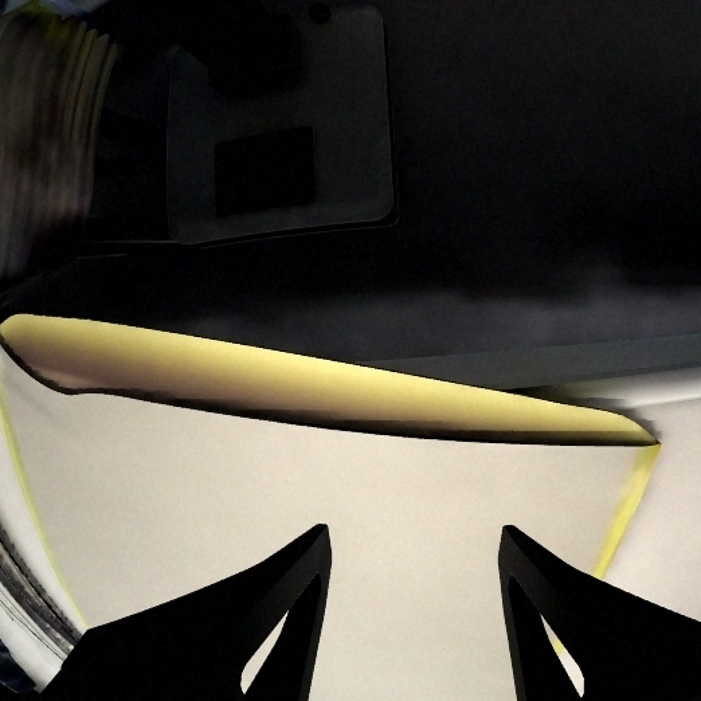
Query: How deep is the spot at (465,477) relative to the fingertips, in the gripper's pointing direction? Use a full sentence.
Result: The approach-axis offset between the TCP and the spot at (465,477) is 2.4 inches.
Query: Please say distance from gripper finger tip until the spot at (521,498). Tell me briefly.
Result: Distance from the fingertips to the spot at (521,498): 3.4 inches.
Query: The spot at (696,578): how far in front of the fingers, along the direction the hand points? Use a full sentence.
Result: The fingertips would draw level with the spot at (696,578) after a forward move of 2.8 inches.
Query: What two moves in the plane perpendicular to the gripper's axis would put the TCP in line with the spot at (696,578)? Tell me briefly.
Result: You'd move 8.2 inches right and 5.2 inches down.
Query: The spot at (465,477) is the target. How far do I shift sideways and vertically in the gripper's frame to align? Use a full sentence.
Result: It's 0.9 inches right and 0.6 inches down in the gripper's frame.
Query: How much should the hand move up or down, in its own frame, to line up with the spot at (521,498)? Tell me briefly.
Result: Shift 1.2 inches down.
